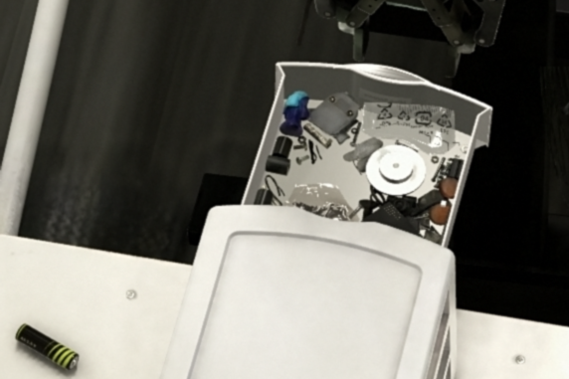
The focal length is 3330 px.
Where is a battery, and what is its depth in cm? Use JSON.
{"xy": [49, 346], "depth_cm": 248.5}
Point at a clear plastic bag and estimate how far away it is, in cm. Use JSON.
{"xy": [385, 123], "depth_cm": 247.1}
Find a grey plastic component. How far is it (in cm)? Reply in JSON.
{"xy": [335, 120], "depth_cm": 247.0}
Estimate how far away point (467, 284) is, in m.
3.484
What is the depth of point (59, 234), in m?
3.512
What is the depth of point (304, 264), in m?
2.345
